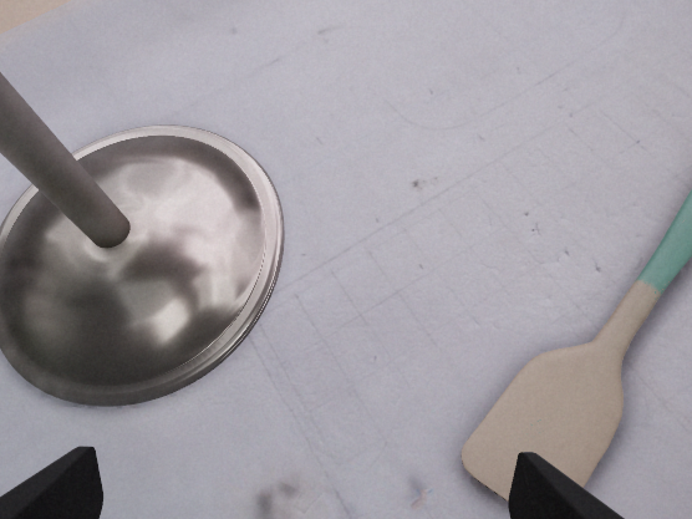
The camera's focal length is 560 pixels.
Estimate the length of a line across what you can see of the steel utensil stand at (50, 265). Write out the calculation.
Real size ≈ 12.6 cm
Edges: (6, 359), (112, 134)
Size in pixels = sqrt((112 - 6)^2 + (359 - 134)^2) = 249 px
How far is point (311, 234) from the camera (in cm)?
26.6
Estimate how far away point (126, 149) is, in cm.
29.0
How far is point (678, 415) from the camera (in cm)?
21.3
